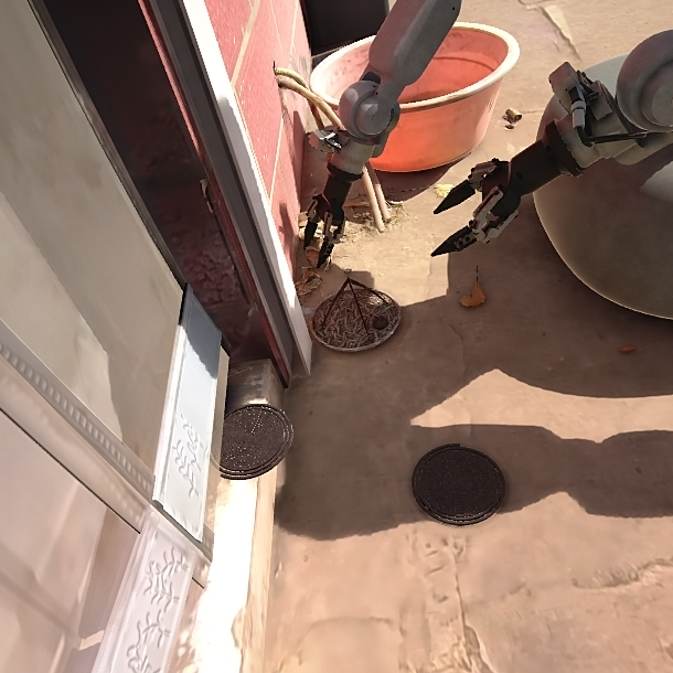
Can you tell how far the black disc located at (447, 487) is from the camera in feet? Just the number. Answer: 2.6
How far into the scene is the spot at (534, 467), counting from the camera in feet? Just the number. Answer: 2.6
For this image, is the camera closer to the spot at (384, 359) or not, when compared with the spot at (466, 93)? Write 1 for yes and 0 for no. Answer: 1
What distance separates the spot at (642, 7) from the camera in feet? Just the number. Answer: 6.1
Depth of the spot at (403, 201) from the viewer in feet? Just the number. Answer: 4.3
Is the gap between the camera and the spot at (491, 7) smaller than 10 feet? Write 1 for yes and 0 for no. Answer: 1
What is the depth value of the spot at (487, 0) in feet? Just the number. Answer: 7.0
